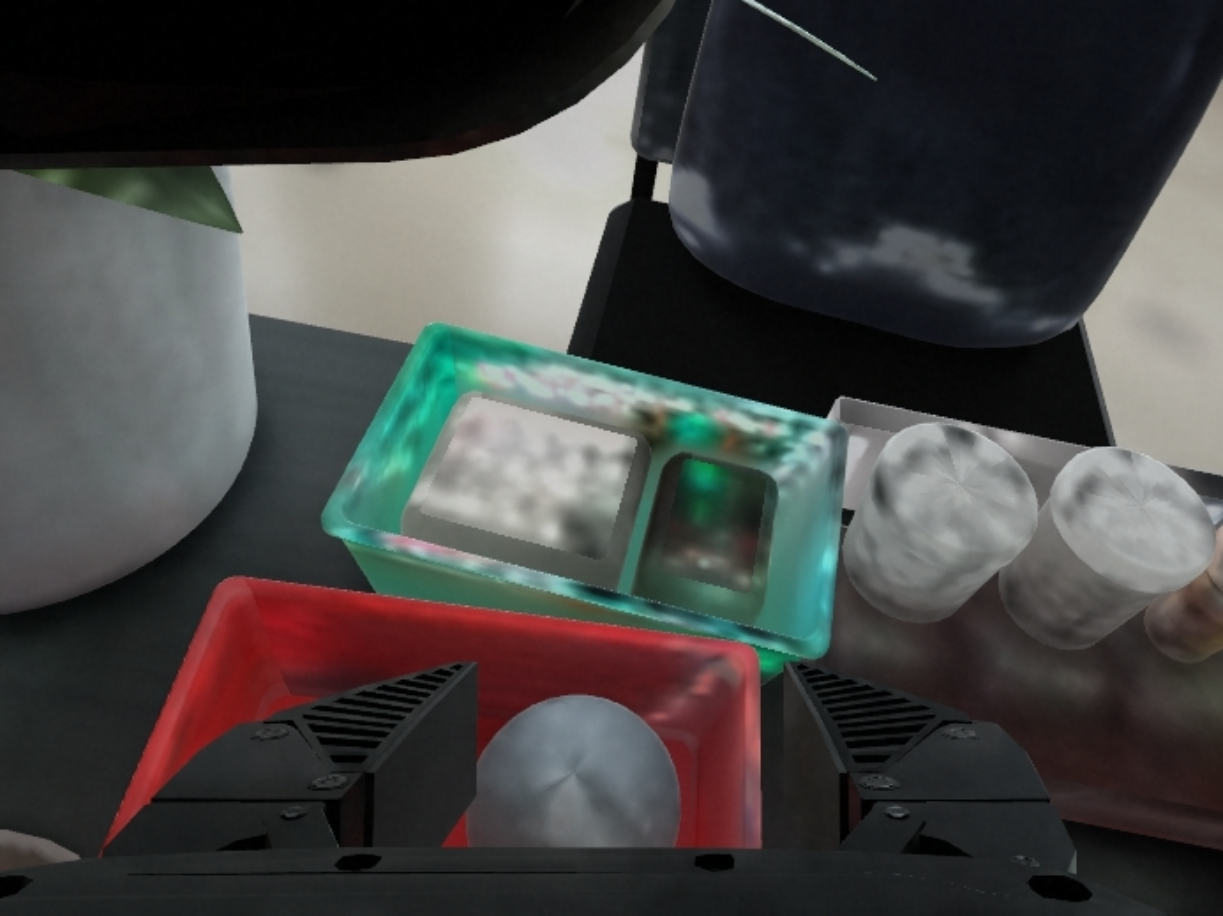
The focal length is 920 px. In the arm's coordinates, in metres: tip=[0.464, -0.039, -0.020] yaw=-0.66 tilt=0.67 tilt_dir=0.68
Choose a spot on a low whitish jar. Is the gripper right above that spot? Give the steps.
Low whitish jar: at (869, 570)
Where the gripper would land: (609, 783)
Offset right in the image: about 0.083 m
Offset up in the image: about 0.078 m
Image right, in the arm's axes = (cos(yaw), sin(yaw)) = (cos(-0.66), sin(-0.66)) = (0.790, -0.613)
Image up, in the arm's axes = (-sin(yaw), cos(yaw)) = (0.613, 0.790)
Move = offset right * image right + offset up * image up = 0.083 * (0.790, -0.613) + 0.078 * (0.613, 0.790) = (0.113, 0.011) m
Goal = tip + move = (0.464, -0.039) + (0.113, 0.011) = (0.577, -0.028) m
Distance to move = sqrt(0.113^2 + 0.011^2) = 0.114 m
Lined up (within 0.02 m)? 0.114 >= 0.02, so no
